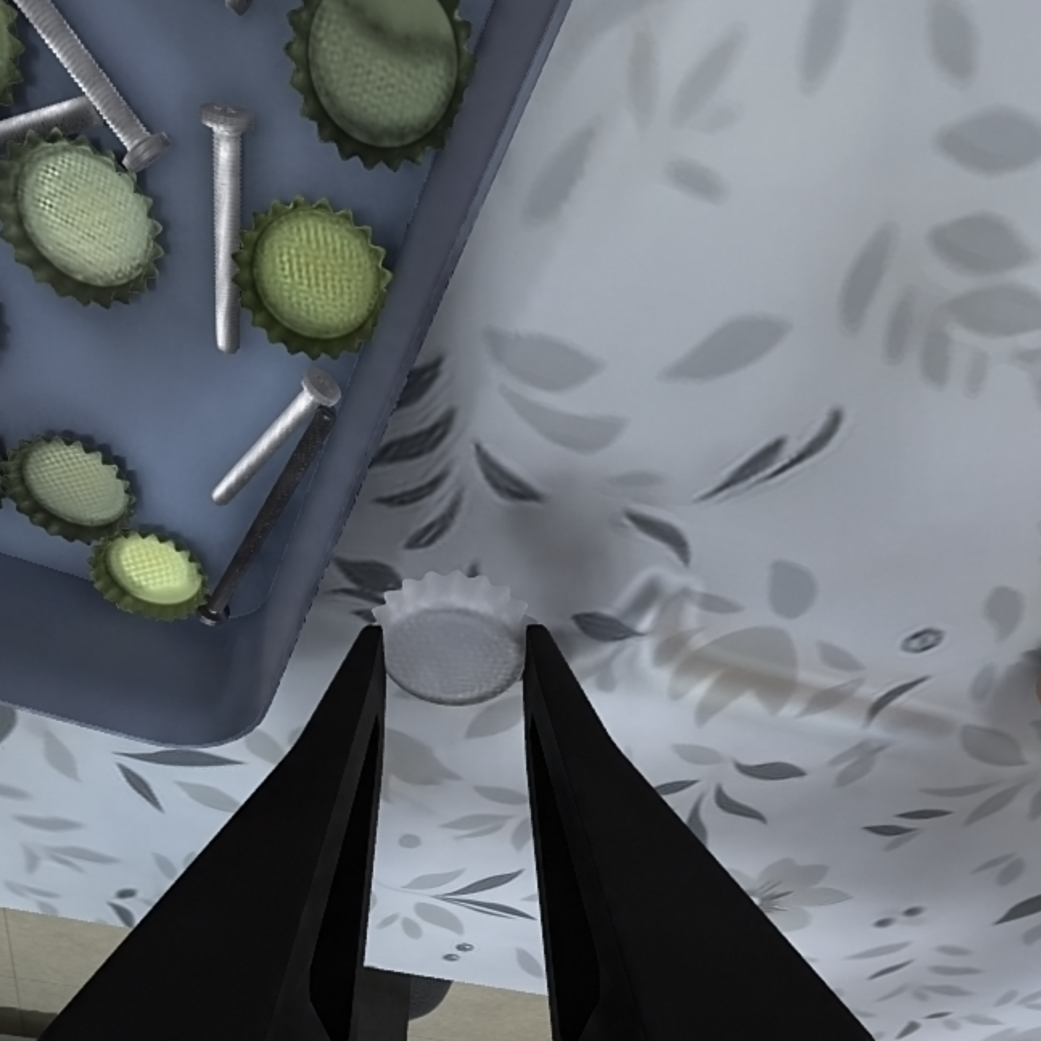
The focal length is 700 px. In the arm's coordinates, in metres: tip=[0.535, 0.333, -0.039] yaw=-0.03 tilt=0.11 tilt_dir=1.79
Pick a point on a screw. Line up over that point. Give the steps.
Screw: pixel (226, 179)
Spot straight below the gripper: (460, 469)
Gap right in the image ≈ -0.043 m
Gap up in the image ≈ 0.068 m
Image right, in the arm's axes = (cos(yaw), sin(yaw)) = (cos(-0.03), sin(-0.03)) = (1.000, -0.030)
Image up, in the arm's axes = (-sin(yaw), cos(yaw)) = (0.030, 1.000)
Move = gap right · image right + gap up · image up = -0.043 · (1.000, -0.030) + 0.068 · (0.030, 1.000) = (-0.041, 0.069) m
Target = tip + move = (0.535, 0.333) + (-0.041, 0.069) = (0.494, 0.402) m
Distance to move = √((-0.041)² + 0.069²) = 0.080 m
Lined up before moving (within 0.02 m)? 0.080 ≥ 0.02, so no
